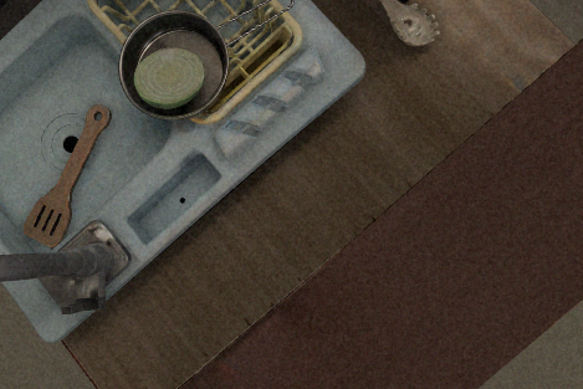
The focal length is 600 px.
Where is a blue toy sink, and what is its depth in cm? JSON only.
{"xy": [153, 196], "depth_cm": 56.7}
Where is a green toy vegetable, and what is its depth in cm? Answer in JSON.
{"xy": [158, 87], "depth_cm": 52.0}
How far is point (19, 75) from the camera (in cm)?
62.2
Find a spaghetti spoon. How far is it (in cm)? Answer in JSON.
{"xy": [410, 27], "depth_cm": 59.9}
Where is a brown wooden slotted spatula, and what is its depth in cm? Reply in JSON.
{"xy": [40, 230], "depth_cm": 62.8}
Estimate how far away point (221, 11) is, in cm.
62.1
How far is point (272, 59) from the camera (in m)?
0.547
